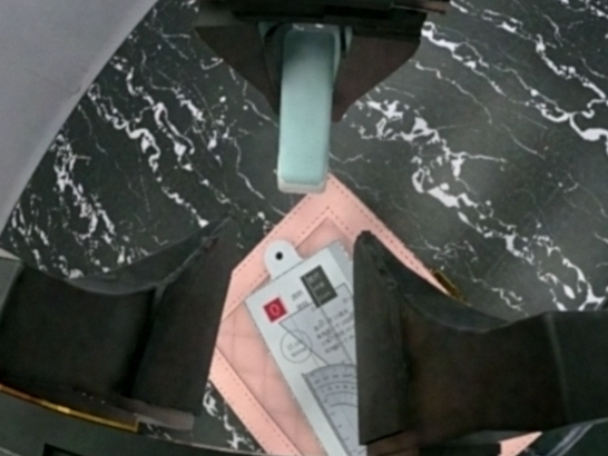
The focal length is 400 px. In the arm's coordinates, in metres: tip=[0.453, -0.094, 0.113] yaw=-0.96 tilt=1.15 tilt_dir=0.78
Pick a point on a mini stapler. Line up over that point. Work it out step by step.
Mini stapler: pixel (313, 119)
Spot straight below the gripper: (364, 250)
Error right in the image ≈ 0.000 m
Error up in the image ≈ 0.042 m
Image right, in the arm's axes = (cos(yaw), sin(yaw)) = (cos(-0.96), sin(-0.96)) = (0.574, -0.819)
Image up, in the arm's axes = (-sin(yaw), cos(yaw)) = (0.819, 0.574)
Move = error right * image right + error up * image up = 0.000 * (0.574, -0.819) + 0.042 * (0.819, 0.574) = (0.034, 0.024) m
New position = tip + move = (0.453, -0.094) + (0.034, 0.024) = (0.487, -0.070) m
Distance to move = sqrt(0.034^2 + 0.024^2) = 0.042 m
Lined up to begin with (within 0.02 m)? 0.042 >= 0.02, so no
